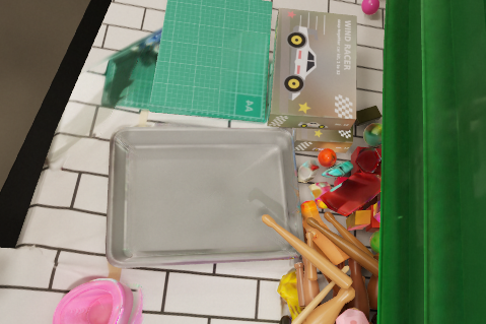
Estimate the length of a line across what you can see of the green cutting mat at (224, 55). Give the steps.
Real size: about 22.0 cm
Opposite edges: (158, 49), (268, 59)
Size in the image = sqrt((268 - 158)^2 + (59 - 49)^2) = 110 px
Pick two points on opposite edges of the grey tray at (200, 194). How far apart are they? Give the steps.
Real size: about 32.6 cm
Opposite edges: (107, 197), (300, 197)
Size in the image = 300 - 107 = 193 px
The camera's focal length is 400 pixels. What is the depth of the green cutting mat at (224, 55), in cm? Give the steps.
Depth = focal length * real size / size in the image = 400 * 22.0 / 110 = 80.0 cm
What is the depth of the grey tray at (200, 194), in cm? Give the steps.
Depth = focal length * real size / size in the image = 400 * 32.6 / 193 = 67.6 cm
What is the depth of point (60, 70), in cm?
110.6
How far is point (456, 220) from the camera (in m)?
0.461
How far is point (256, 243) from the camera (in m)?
0.706
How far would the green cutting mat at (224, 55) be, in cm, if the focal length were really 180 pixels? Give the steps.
Depth = focal length * real size / size in the image = 180 * 22.0 / 110 = 36.0 cm
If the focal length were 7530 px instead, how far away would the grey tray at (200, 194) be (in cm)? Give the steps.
Depth = focal length * real size / size in the image = 7530 * 32.6 / 193 = 1271.9 cm
